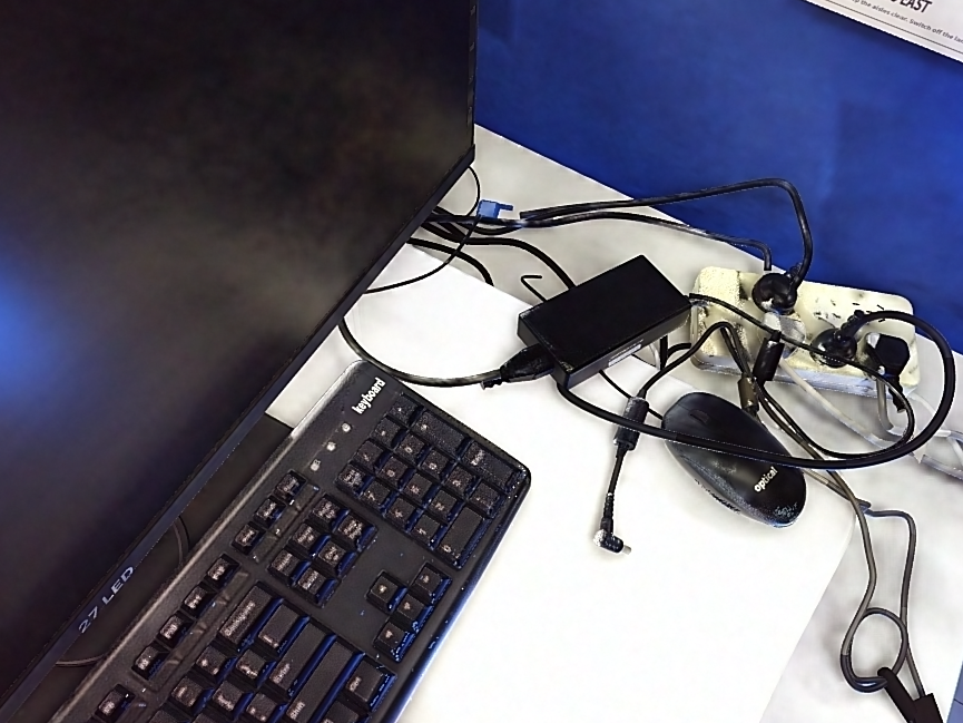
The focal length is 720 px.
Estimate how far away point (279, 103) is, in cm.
25.7
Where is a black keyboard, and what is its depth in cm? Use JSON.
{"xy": [244, 644], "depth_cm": 41.1}
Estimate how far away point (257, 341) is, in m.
0.33
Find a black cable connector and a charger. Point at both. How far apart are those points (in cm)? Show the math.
Black cable connector: at (914, 711), depth ≈ 49.2 cm
Charger: at (581, 318), depth ≈ 53.3 cm
Offset in the image plane ≈ 35.1 cm
Depth offset = 53.3 - 49.2 = 4.1 cm
Distance = sqrt(offset in the image plane^2 + depth offset^2) = sqrt(35.1^2 + 4.1^2) = 35.3 cm
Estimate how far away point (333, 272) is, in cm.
35.9
